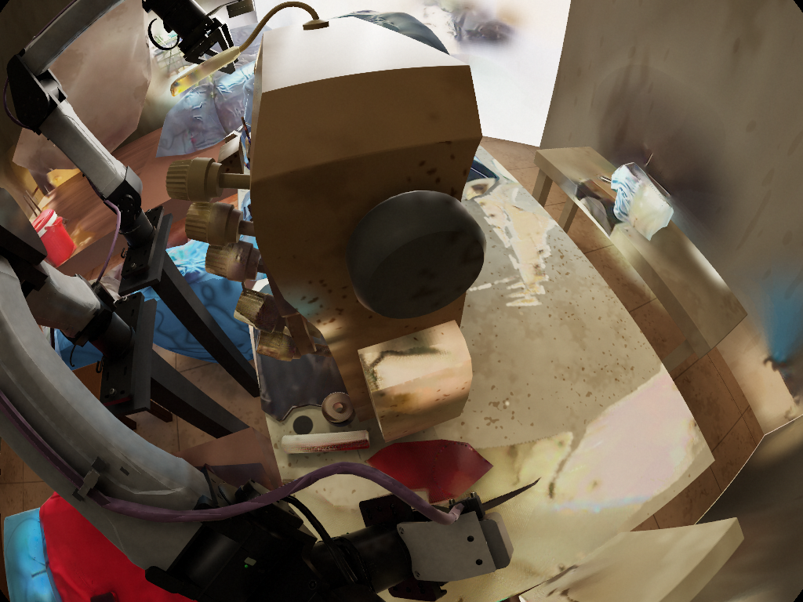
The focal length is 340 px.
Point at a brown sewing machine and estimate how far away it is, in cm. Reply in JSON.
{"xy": [355, 109], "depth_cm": 14.2}
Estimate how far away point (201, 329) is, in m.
0.788
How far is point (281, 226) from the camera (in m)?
0.156
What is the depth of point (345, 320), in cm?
23.2
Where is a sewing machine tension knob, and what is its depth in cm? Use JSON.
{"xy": [205, 173], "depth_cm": 17.5}
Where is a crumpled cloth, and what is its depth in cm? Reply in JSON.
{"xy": [638, 208], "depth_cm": 89.4}
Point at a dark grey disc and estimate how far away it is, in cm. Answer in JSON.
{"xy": [387, 244], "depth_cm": 15.1}
